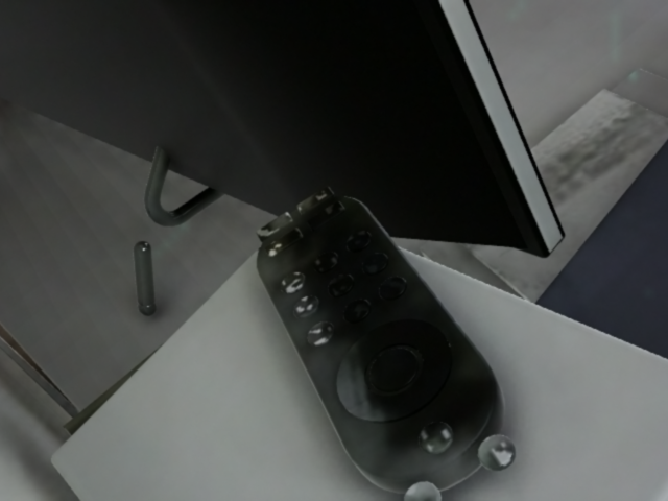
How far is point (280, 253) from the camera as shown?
0.24m

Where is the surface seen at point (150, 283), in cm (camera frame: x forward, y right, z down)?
(51.7, -11.5, 2.1)

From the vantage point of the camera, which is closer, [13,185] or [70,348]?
[70,348]

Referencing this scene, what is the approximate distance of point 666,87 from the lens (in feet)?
1.49

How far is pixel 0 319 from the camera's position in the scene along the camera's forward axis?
60.9 centimetres

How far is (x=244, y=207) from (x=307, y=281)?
0.35 metres

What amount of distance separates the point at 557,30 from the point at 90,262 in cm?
37.0

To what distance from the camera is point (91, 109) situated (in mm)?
547

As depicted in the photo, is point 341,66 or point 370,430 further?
point 341,66

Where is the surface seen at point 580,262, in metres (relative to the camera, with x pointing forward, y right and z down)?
(0.340, 0.102, 0.005)

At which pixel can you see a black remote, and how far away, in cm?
(432, 424), 17.9 cm

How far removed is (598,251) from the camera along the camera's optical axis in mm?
341

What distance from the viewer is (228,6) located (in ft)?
1.04

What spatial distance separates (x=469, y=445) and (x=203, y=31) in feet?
0.72

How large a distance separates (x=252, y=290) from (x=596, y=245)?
0.16 meters

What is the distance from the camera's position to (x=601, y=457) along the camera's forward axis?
0.17 metres

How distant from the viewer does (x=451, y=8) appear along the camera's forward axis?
11.14 inches

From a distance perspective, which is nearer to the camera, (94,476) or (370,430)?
(370,430)
